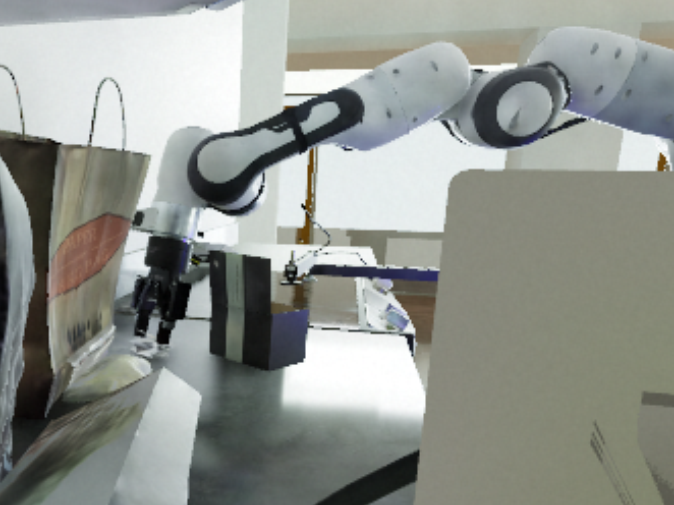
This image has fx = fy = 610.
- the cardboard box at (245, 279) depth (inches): 35
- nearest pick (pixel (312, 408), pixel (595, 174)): pixel (595, 174)
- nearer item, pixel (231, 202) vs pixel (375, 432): pixel (375, 432)
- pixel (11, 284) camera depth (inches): 8
